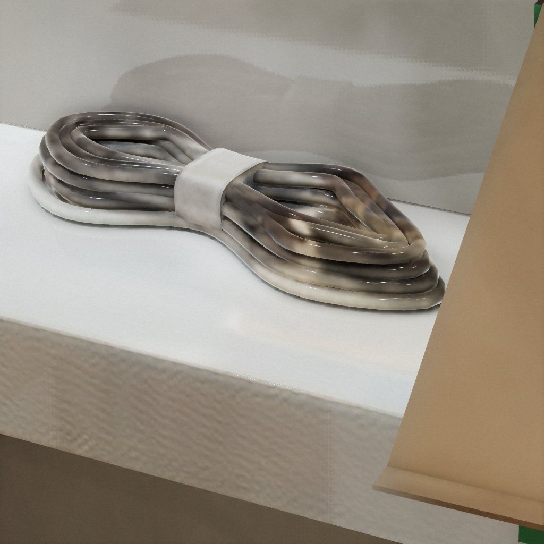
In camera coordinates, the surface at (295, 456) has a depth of 64 cm.
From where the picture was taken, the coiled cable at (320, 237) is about 68 cm away.
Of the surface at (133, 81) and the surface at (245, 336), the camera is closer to the surface at (245, 336).
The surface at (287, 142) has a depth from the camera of 75 cm.
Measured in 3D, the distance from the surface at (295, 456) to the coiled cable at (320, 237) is 8 cm.
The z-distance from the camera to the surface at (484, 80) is 70 cm.
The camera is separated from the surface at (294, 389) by 63 cm.
